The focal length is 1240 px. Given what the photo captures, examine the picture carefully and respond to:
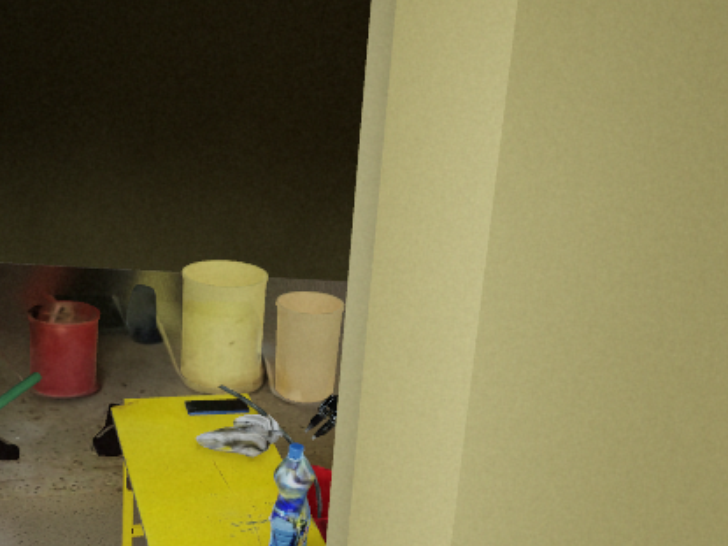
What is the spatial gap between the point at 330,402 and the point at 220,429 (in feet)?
1.114

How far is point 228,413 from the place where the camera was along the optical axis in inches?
127.30

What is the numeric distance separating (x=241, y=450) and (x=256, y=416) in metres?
0.116

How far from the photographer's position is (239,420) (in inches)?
121.32

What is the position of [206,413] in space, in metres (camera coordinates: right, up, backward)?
(-0.406, -0.362, -3.216)

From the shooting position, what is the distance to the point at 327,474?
351.1 cm

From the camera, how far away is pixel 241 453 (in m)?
3.016

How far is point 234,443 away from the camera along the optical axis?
3.021 m

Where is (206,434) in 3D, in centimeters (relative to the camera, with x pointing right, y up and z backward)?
(-38.5, -39.5, -304.8)

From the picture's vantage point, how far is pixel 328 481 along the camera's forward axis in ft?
11.520

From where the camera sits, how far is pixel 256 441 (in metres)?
3.032

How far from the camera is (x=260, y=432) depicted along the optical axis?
10.051ft
